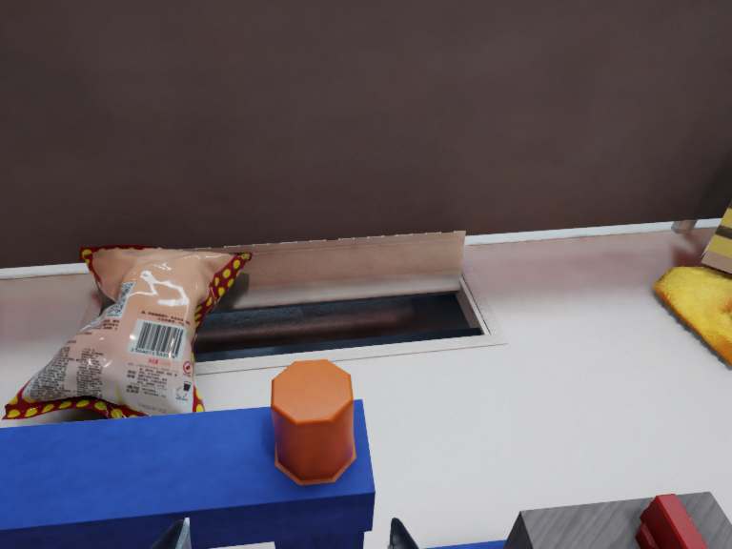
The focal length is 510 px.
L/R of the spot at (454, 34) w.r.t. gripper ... Right.
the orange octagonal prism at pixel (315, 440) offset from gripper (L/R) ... Right: 3 mm.
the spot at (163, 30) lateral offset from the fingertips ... Left: 132 mm.
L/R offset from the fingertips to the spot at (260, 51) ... Left: 60 mm.
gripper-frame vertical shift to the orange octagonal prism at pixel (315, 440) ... Up: 2 mm.
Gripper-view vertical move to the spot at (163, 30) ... Up.
